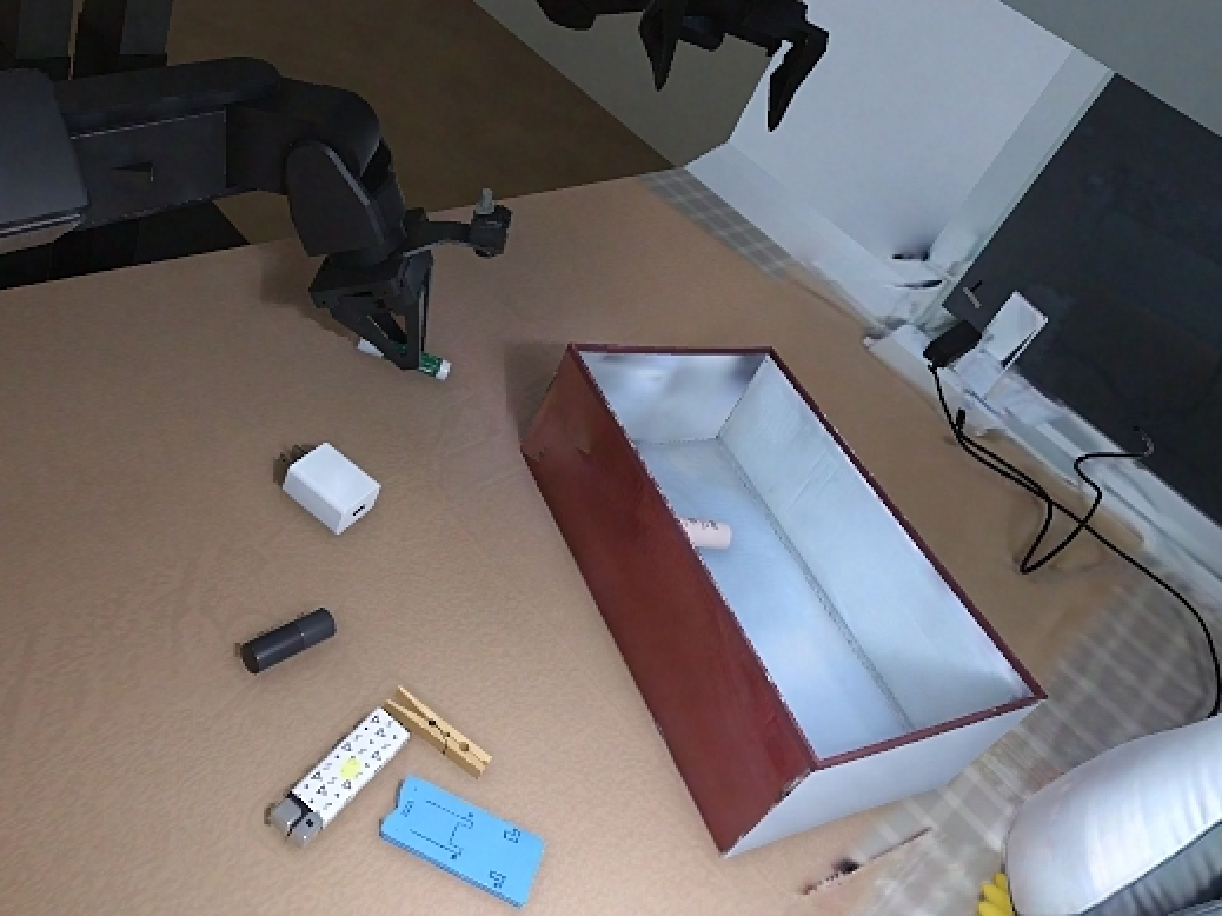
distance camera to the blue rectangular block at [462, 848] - 54.2 cm
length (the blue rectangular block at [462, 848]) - 7.8 cm
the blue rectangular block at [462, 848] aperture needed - 3.5 cm
